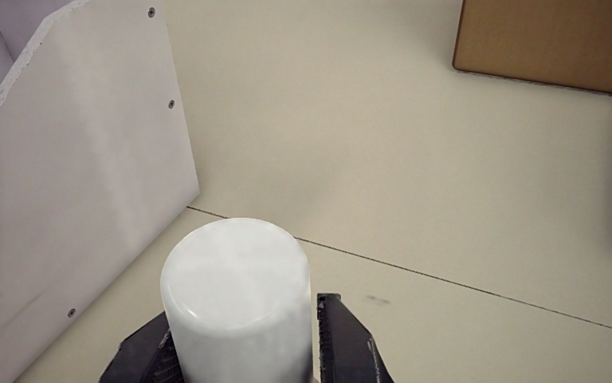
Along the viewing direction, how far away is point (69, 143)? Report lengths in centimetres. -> 23.9 centimetres
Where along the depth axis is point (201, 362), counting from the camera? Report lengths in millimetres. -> 91 millimetres
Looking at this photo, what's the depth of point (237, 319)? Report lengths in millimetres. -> 84 millimetres
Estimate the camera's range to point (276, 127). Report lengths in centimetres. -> 38.0 centimetres
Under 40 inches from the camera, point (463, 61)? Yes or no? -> yes
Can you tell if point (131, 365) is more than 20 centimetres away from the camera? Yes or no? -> no
